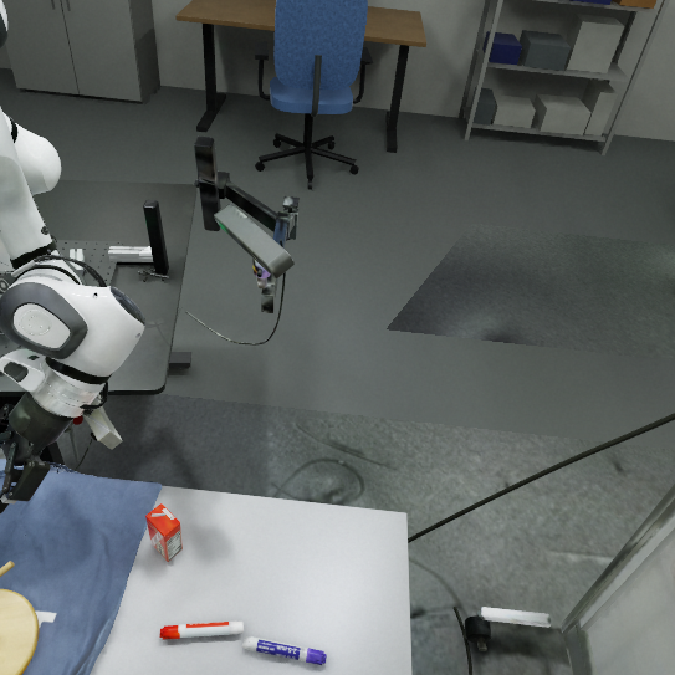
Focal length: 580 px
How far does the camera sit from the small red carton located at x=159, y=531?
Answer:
35.6 inches
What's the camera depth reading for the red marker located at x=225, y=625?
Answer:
34.6 inches
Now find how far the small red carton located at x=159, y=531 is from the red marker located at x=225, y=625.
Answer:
6.7 inches
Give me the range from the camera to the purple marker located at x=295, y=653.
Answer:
34.0 inches
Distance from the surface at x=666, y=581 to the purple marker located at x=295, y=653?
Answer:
31.5 inches
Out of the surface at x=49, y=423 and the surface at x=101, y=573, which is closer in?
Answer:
the surface at x=49, y=423
